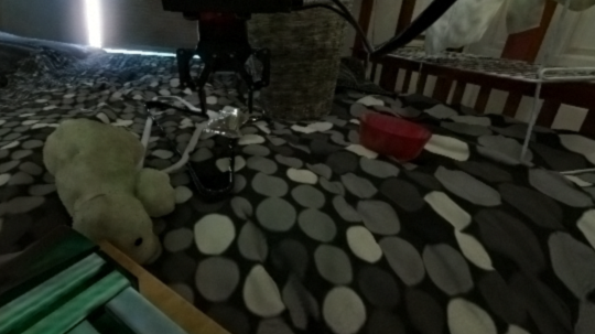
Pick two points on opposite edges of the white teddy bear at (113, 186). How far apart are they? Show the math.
True size: about 13.5 cm
Edge pixels: (43, 150), (166, 214)
Apparent size = sqrt((166 - 43)^2 + (214 - 150)^2) = 139 px
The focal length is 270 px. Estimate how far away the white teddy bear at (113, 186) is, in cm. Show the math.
Distance = focal length * true size / apparent size = 270 * 13.5 / 139 = 26.2 cm
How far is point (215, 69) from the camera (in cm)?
41.7
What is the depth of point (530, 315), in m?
0.300
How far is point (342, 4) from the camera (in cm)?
28.8
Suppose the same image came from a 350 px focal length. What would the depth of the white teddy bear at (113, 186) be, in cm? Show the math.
Distance = focal length * true size / apparent size = 350 * 13.5 / 139 = 34.0 cm
